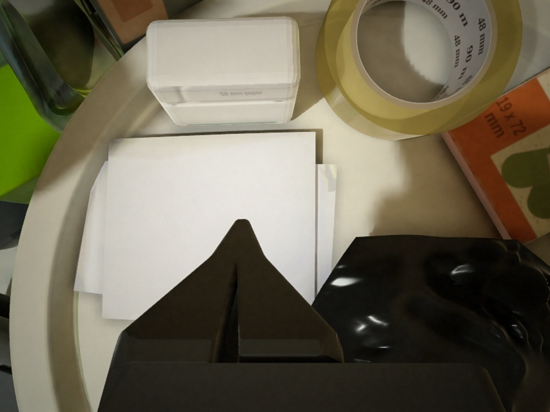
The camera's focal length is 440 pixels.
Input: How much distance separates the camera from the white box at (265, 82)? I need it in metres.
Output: The picture puts the white box at (265, 82) at a depth of 0.219 m.
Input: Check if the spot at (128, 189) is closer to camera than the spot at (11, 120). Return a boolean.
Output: true
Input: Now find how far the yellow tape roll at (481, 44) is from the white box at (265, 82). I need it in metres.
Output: Measured point to point, the white box at (265, 82) and the yellow tape roll at (481, 44) are 0.130 m apart.
